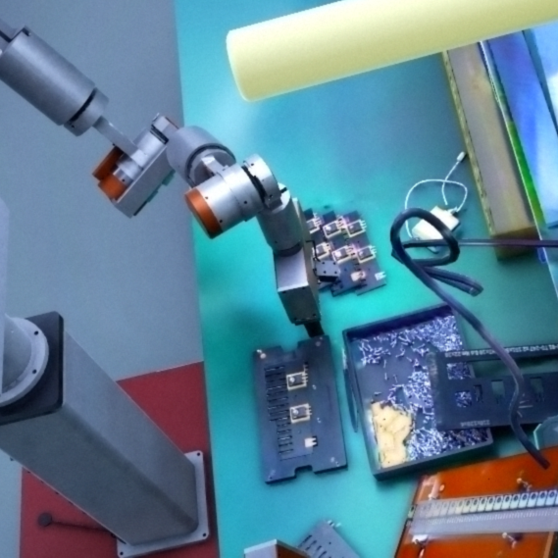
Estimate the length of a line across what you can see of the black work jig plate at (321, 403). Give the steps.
Real size ≈ 12.2 cm
Edges: (258, 415), (339, 404)
Size in the image = √((339 − 258)² + (415 − 404)²) = 82 px
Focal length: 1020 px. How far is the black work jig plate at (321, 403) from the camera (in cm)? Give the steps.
Distance from the camera = focal length × real size ÷ size in the image = 1020 × 12.2 ÷ 82 = 151.8 cm
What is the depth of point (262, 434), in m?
1.476
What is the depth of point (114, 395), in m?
1.608
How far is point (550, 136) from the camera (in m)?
1.275
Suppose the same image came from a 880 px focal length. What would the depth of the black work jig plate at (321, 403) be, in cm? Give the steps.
Distance from the camera = focal length × real size ÷ size in the image = 880 × 12.2 ÷ 82 = 130.9 cm
